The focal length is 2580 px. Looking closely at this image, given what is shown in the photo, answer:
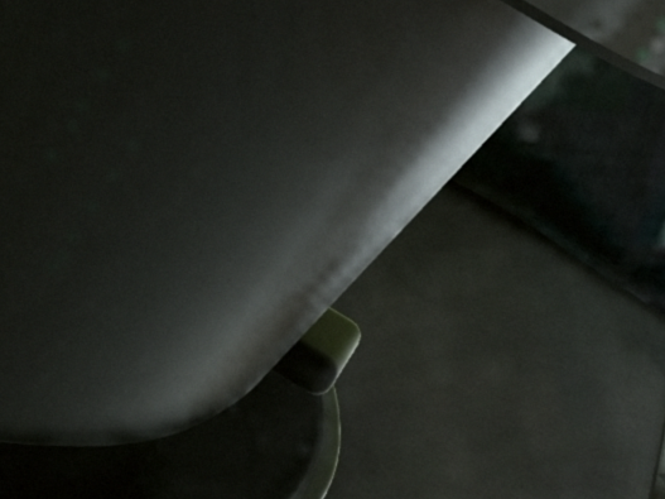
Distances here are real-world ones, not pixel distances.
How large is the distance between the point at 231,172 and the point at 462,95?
25mm

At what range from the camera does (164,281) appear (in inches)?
9.86

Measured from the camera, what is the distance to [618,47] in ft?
0.610

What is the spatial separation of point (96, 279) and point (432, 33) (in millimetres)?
40

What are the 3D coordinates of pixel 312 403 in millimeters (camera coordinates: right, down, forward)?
(-3, 20, 331)

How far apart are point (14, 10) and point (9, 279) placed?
31 mm

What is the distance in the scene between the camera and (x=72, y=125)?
23.3cm

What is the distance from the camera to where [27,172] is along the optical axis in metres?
0.236

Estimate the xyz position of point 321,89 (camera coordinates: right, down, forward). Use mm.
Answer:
(-1, -15, 237)

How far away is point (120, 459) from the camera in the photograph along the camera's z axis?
30.1cm

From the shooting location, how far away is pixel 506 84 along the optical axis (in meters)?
0.256

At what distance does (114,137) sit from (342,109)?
0.072 ft

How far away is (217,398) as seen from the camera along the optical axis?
10.94 inches

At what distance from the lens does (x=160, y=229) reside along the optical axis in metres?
0.244

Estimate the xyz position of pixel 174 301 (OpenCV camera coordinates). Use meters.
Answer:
(-0.016, 0.005, 0.254)

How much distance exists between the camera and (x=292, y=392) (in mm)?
337
